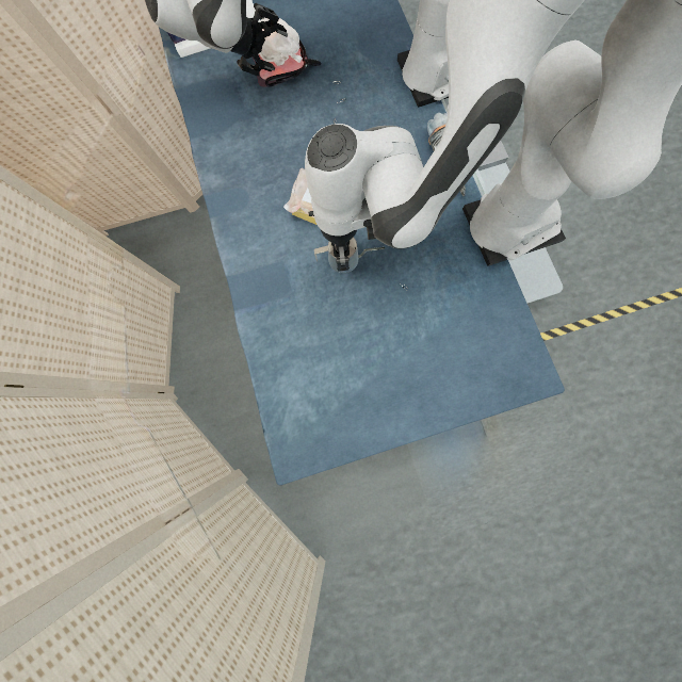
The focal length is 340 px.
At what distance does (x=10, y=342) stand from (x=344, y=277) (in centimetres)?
83.2

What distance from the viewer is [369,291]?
86.5 cm

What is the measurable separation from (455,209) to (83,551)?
112.3 cm

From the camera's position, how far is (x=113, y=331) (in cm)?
118.2

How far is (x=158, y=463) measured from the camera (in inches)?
41.68

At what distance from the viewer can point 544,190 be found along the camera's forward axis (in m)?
0.639

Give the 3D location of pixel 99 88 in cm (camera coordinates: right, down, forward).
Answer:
(-75.0, -78.3, 105.2)

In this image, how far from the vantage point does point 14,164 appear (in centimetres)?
118.4

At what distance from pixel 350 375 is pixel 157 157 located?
4.056 ft

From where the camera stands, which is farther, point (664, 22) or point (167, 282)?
point (167, 282)

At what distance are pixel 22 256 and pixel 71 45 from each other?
611 millimetres

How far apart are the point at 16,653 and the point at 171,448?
29.15 inches

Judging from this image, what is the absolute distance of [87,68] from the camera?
99.9 centimetres

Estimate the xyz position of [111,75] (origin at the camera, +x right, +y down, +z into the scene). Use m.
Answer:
(-0.715, -0.828, 1.055)

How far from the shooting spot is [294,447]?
80.4 centimetres

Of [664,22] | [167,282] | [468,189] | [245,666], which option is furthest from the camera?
[167,282]

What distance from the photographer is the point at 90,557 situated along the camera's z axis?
0.646 metres

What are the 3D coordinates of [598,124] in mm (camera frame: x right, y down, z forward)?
(356, -300, 469)

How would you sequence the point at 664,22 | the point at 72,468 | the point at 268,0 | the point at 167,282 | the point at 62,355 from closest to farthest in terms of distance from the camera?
the point at 664,22, the point at 72,468, the point at 62,355, the point at 268,0, the point at 167,282

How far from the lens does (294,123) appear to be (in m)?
0.960

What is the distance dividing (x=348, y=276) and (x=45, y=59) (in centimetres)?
103.1

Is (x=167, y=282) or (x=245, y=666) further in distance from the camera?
(x=167, y=282)
